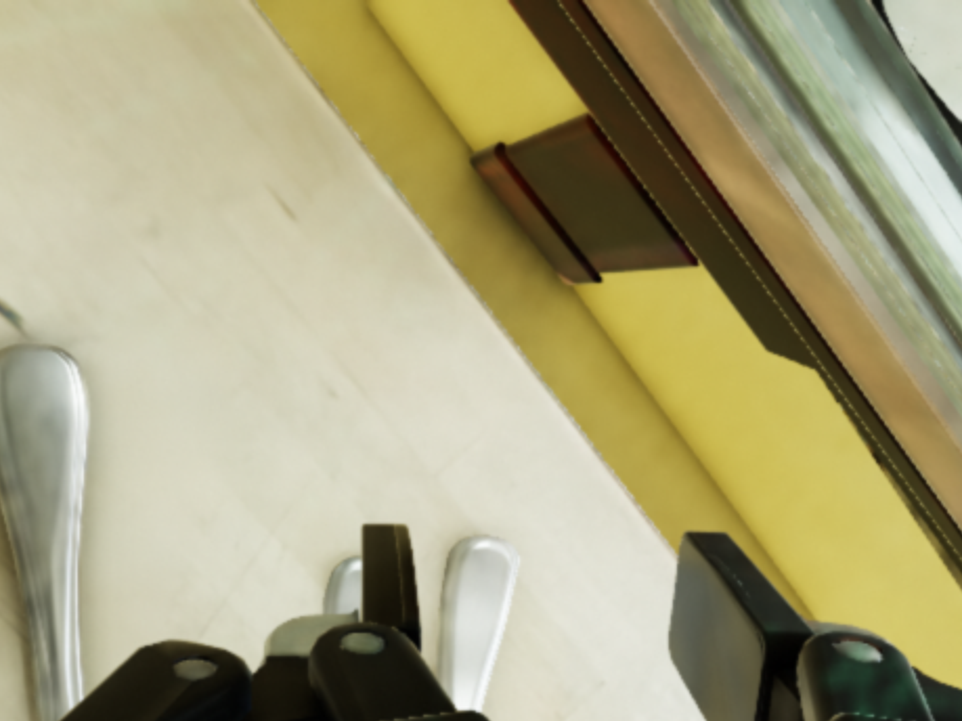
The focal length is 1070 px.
Query: How far ahead along the tool axis is the spot at column 719, row 424 from the TCP in cm?
Result: 36.8 centimetres in the pointing direction.
Query: How far ahead along the tool axis is the spot at column 841, row 424 from the TCP in cm?
Result: 27.4 centimetres in the pointing direction.
Query: How far ahead along the tool axis is the spot at column 678, row 384 from the TCP in cm?
Result: 38.1 centimetres in the pointing direction.
Query: Estimate how far the spot at column 678, row 384 sits to the left or right of the gripper tips. [cm]
Result: It comes to 13.7 centimetres right.
Query: Sideways, where's the spot at column 719, row 424 compared to the fingertips in cm?
Result: 15.6 centimetres right or so.
Query: Lateral offset, tool tip to the spot at column 841, row 424 in cm?
Result: It comes to 17.4 centimetres right.
